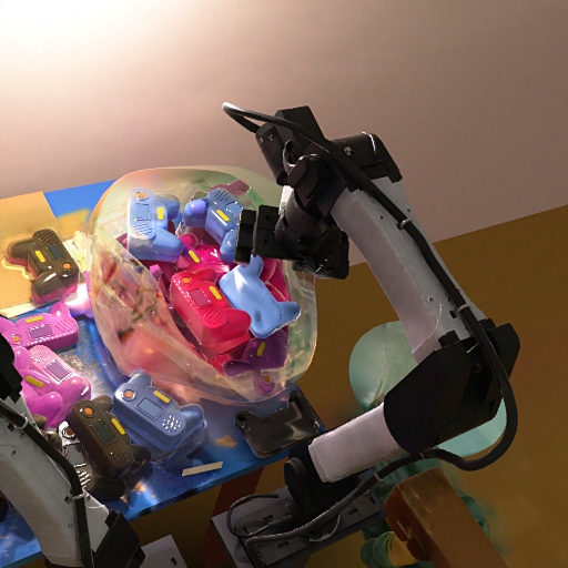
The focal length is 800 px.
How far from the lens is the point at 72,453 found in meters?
1.02

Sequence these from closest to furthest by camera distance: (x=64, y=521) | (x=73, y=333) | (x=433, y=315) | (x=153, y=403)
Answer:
(x=433, y=315) → (x=64, y=521) → (x=153, y=403) → (x=73, y=333)

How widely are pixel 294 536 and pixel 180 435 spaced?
232 millimetres

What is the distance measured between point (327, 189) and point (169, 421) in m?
0.45

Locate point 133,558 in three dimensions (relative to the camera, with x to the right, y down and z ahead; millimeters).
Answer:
(-166, 302, 879)

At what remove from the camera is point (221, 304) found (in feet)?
3.56

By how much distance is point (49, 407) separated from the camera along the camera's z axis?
3.327 feet

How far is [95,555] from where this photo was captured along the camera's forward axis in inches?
31.26

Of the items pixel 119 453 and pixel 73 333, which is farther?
pixel 73 333

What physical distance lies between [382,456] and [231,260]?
43.0 cm

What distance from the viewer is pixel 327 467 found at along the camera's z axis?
0.92 metres

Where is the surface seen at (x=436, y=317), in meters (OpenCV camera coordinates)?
(0.134, 0.030, 0.701)

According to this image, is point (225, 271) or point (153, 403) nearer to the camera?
point (153, 403)

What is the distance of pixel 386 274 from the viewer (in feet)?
2.44

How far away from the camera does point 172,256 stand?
3.700 ft

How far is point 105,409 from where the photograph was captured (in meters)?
1.06

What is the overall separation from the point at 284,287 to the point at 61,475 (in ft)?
1.71

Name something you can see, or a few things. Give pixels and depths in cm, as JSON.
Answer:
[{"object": "pink toy", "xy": [206, 307], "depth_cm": 107.4}, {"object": "blue toy", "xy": [162, 245], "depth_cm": 111.3}, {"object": "black controller", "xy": [276, 438], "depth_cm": 113.4}]
